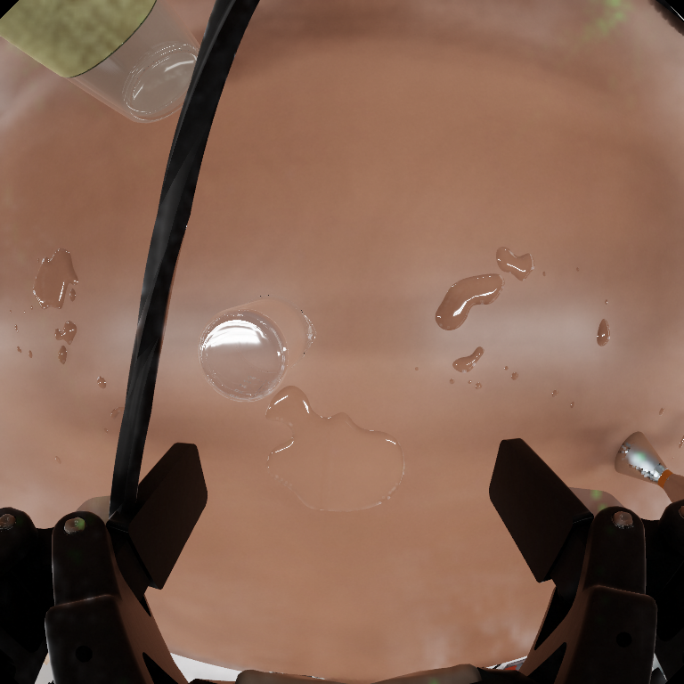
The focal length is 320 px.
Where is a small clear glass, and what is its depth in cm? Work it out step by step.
Pixel: (235, 359)
Edges: (220, 312), (285, 377)
Size in the image = sqrt((285 - 220)^2 + (377 - 312)^2) = 92 px
Real size: about 4.0 cm
Depth = focal length * real size / size in the image = 320 * 4.0 / 92 = 13.9 cm
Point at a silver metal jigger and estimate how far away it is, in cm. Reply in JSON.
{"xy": [647, 460], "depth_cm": 17.6}
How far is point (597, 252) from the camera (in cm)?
17.6
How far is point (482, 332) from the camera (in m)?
0.190
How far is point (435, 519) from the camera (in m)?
0.218
